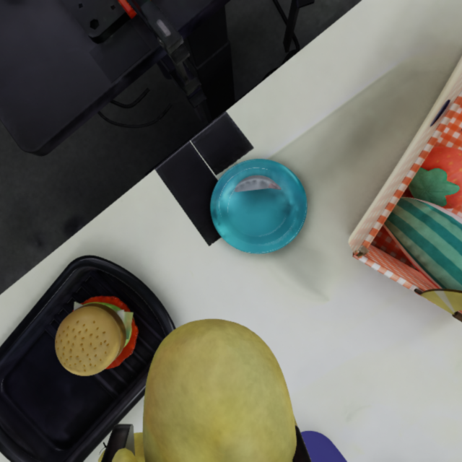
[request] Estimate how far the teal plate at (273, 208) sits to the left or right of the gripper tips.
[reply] Right by 0.075 metres
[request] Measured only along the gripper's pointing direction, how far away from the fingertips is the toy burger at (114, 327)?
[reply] Around 0.175 metres
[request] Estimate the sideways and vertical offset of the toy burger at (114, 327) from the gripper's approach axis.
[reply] Left by 0.086 metres / down by 0.049 metres
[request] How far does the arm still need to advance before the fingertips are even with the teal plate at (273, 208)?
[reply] Around 0.222 metres
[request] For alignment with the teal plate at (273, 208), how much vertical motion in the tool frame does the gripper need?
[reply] Up by 0.062 metres
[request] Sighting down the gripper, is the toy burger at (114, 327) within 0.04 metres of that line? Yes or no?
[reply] No
